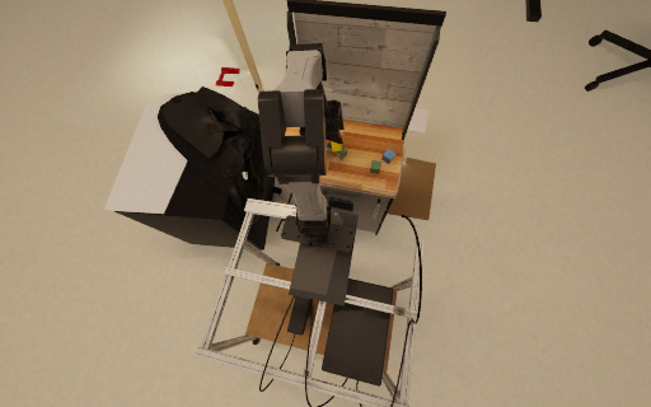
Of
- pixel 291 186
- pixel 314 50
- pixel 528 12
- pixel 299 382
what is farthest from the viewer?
pixel 528 12

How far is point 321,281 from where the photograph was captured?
2.392ft

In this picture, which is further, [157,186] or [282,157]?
[157,186]

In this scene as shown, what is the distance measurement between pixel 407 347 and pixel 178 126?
3.301 ft

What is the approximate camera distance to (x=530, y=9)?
1753 mm

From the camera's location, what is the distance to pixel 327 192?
95.8cm

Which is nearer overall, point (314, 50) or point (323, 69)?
point (314, 50)

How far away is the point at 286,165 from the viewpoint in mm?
404

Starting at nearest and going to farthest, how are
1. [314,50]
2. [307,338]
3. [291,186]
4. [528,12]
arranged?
1. [291,186]
2. [314,50]
3. [307,338]
4. [528,12]

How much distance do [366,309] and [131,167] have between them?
92.7 centimetres

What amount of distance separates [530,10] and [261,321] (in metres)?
2.395

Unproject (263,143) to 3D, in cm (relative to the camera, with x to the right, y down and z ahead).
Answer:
(-8.8, -8.7, 39.3)

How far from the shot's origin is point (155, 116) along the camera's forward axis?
1.041m

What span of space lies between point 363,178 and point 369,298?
13.90 inches

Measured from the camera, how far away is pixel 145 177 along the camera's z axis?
0.948 metres

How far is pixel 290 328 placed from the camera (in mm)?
1011

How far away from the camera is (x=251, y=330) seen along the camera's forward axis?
1.052 metres

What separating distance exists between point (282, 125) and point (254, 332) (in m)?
0.911

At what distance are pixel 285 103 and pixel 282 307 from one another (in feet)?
2.879

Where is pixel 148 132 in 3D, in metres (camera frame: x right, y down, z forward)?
(-0.657, -0.261, 1.016)

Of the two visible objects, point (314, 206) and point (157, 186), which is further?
point (157, 186)

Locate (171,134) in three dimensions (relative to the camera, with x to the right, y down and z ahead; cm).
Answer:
(-55.7, -25.0, 98.8)

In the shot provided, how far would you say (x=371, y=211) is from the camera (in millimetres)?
1036
